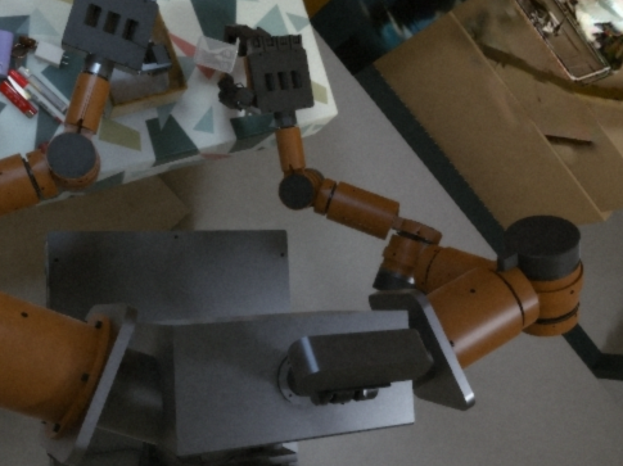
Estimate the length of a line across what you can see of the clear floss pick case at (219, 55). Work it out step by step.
Physical size ≈ 8.2 cm
Endpoints: (196, 48), (234, 60)
Size in pixels = √((234 − 196)² + (60 − 48)²) = 40 px
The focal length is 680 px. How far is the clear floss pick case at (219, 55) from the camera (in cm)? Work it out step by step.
Depth = focal length × physical size / size in pixels = 680 × 8.2 / 40 = 139.4 cm
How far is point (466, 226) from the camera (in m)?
2.329
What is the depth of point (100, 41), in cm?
107.5
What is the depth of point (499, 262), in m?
1.112
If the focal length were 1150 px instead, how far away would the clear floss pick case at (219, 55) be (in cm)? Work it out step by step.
Depth = focal length × physical size / size in pixels = 1150 × 8.2 / 40 = 235.8 cm
